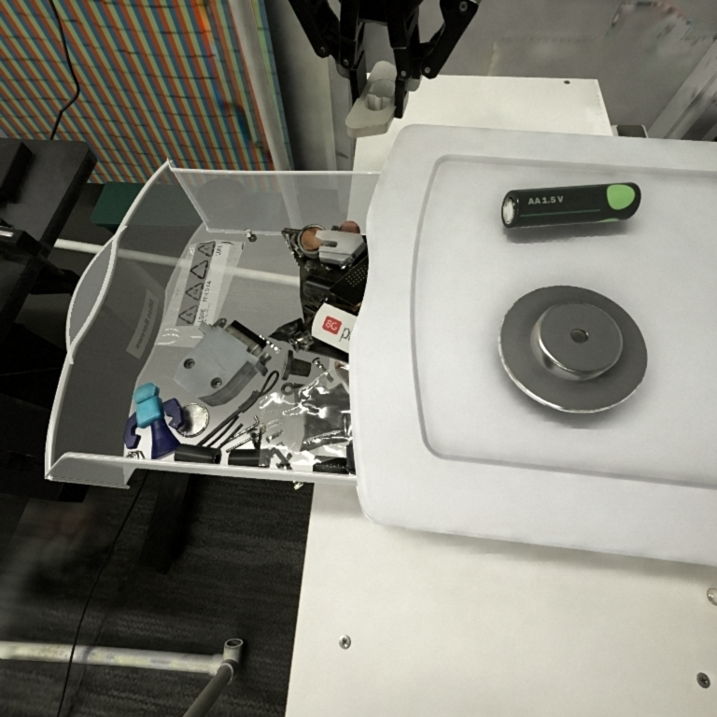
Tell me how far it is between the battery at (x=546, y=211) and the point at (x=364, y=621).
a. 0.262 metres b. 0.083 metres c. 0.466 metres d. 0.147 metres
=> a
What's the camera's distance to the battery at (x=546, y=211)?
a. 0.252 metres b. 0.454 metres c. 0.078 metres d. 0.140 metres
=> d
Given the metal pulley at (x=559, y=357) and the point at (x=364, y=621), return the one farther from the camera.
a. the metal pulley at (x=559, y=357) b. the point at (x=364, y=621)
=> b
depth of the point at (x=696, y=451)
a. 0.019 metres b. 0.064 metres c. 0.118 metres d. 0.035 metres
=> c
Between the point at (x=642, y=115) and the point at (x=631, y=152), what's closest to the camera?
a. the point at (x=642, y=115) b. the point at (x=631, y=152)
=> b
